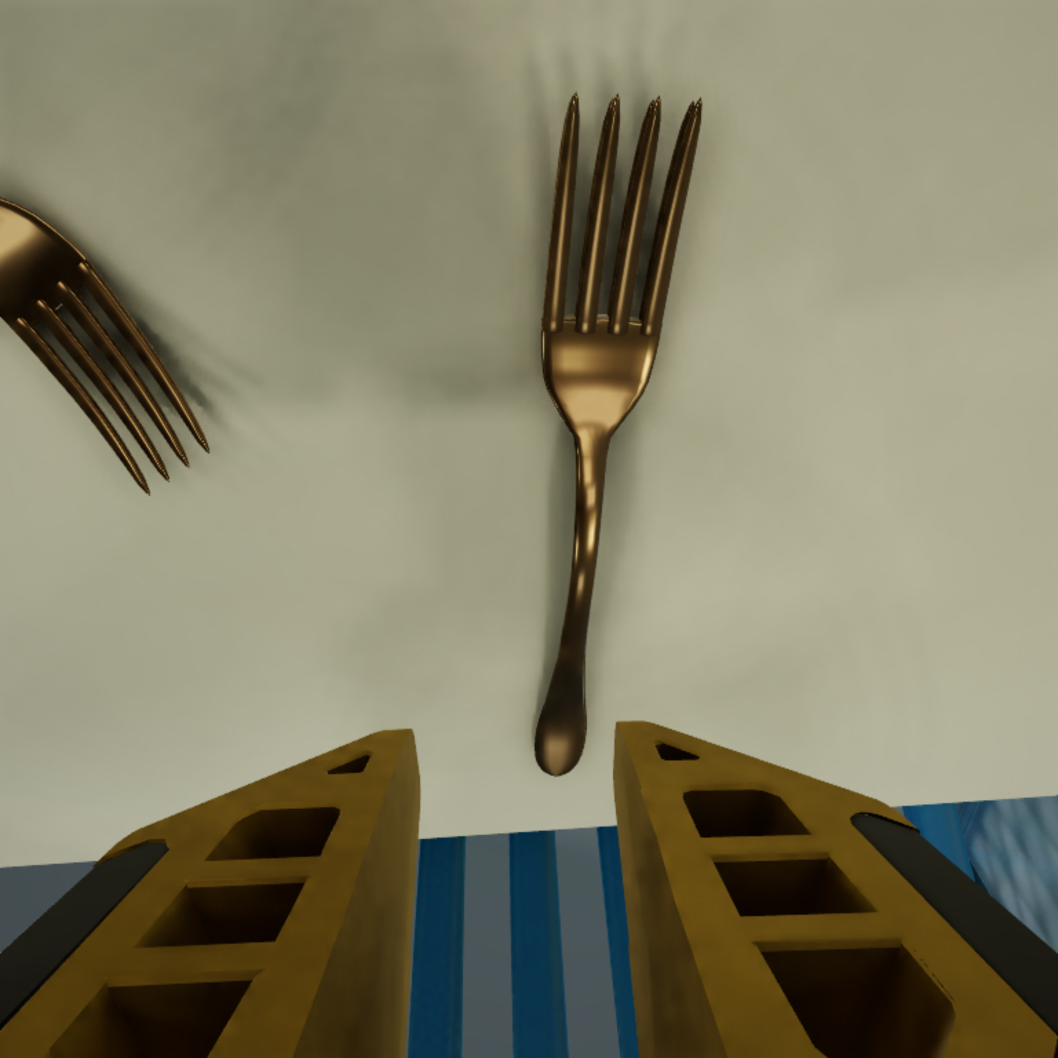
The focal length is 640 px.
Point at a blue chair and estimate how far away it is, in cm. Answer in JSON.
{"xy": [535, 962], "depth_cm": 38.4}
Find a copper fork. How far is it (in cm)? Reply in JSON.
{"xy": [40, 263], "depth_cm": 13.4}
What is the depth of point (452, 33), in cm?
11.5
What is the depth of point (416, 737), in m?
0.225
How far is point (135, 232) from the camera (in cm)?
13.3
